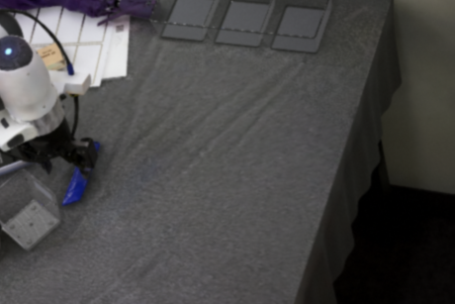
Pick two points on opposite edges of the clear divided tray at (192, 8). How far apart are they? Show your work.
True size ~ 34.0 cm
Edges: (155, 5), (328, 21)
Apparent size = sqrt((328 - 155)**2 + (21 - 5)**2) = 174 px
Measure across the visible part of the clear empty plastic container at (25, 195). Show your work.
True size ~ 11.8 cm
Edges: (3, 183), (47, 233)
Apparent size = sqrt((47 - 3)**2 + (233 - 183)**2) = 67 px
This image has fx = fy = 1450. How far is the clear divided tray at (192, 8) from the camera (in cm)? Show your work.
Depth = focal length * true size / apparent size = 1450 * 34.0 / 174 = 283.3 cm
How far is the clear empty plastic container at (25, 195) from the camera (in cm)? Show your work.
Depth = focal length * true size / apparent size = 1450 * 11.8 / 67 = 255.4 cm
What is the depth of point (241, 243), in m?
2.432
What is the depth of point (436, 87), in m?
2.866
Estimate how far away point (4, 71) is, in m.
2.281
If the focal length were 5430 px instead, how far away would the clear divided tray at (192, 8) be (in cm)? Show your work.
Depth = focal length * true size / apparent size = 5430 * 34.0 / 174 = 1061.0 cm
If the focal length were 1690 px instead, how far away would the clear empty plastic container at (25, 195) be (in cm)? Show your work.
Depth = focal length * true size / apparent size = 1690 * 11.8 / 67 = 297.6 cm
